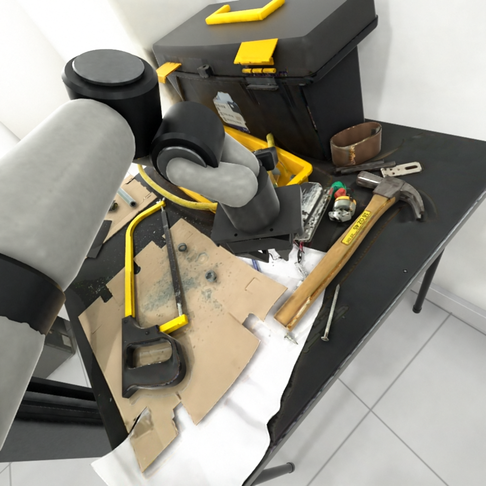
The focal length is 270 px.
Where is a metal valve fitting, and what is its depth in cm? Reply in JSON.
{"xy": [339, 214], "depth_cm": 45.5}
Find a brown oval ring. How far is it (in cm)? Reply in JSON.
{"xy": [365, 142], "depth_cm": 50.2}
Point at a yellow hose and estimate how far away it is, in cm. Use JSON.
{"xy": [168, 194], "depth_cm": 61.9}
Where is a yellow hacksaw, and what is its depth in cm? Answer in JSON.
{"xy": [158, 379], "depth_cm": 40.0}
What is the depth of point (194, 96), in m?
0.709
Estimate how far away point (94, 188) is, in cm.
15.2
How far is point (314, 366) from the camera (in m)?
0.360
